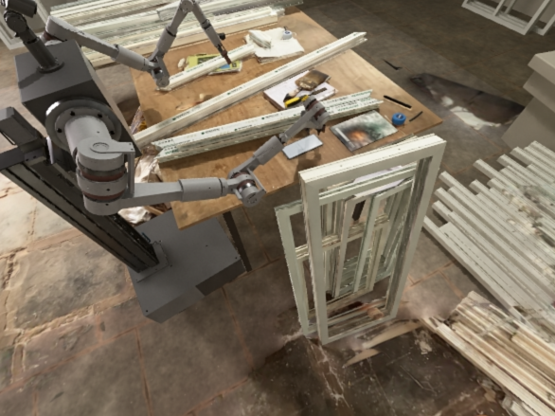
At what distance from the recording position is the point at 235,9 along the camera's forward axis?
185.8cm

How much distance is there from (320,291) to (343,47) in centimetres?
142.5

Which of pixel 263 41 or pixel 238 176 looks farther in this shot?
pixel 263 41

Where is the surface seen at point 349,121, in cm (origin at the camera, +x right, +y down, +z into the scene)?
(34.8, -40.9, 128.5)

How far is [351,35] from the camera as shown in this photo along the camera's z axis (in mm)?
1658

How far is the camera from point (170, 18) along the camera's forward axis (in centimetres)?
177.4

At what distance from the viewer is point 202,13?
119.6 cm

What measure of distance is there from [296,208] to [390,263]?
1.09m

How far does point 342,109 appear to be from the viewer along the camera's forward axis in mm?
1288

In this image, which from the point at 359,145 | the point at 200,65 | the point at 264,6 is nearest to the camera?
the point at 359,145

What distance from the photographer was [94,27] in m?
1.70

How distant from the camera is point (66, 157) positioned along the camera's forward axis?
0.94m

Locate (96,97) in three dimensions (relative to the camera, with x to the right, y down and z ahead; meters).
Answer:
(-0.481, -0.295, 0.740)

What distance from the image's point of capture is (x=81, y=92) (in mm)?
715

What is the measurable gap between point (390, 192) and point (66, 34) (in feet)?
4.30

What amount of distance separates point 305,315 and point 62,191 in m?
1.27

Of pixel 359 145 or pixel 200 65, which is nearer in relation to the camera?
pixel 359 145
